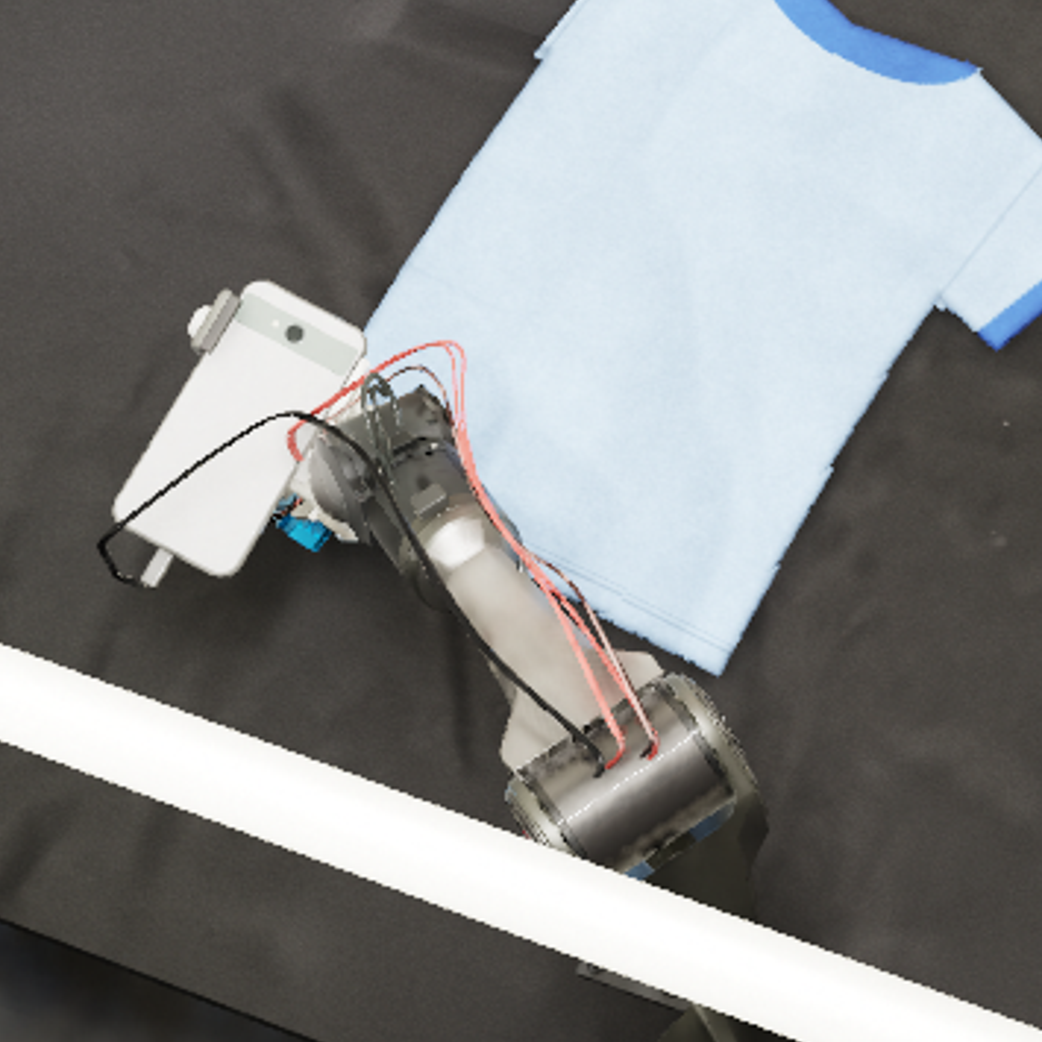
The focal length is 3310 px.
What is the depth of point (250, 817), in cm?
55.0
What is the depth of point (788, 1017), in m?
0.53
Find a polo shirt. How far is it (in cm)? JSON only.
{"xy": [702, 224], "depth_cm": 201.3}
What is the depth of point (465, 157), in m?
2.04
